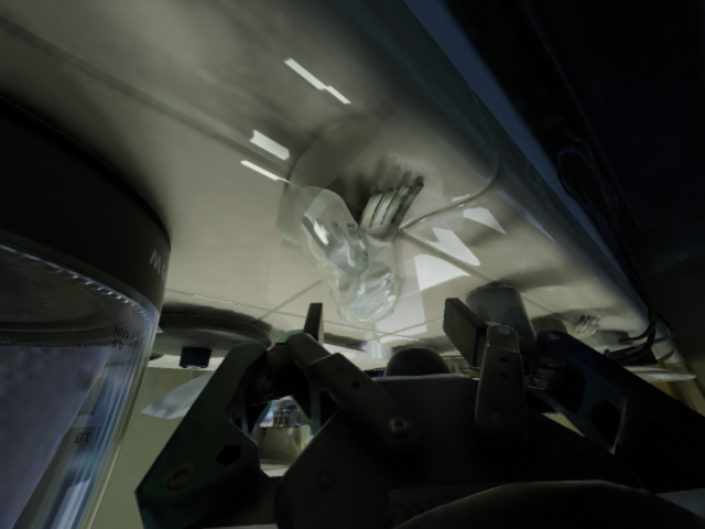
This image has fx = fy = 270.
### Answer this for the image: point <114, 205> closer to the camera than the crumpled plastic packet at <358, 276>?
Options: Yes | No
Yes

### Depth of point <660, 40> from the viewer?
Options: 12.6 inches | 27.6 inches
12.6 inches

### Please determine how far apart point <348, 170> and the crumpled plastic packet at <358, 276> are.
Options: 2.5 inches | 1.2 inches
2.5 inches

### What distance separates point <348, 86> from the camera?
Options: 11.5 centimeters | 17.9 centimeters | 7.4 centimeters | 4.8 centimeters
7.4 centimeters

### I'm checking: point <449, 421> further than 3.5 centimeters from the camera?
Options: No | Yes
Yes

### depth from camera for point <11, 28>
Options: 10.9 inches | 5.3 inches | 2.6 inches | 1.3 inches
2.6 inches

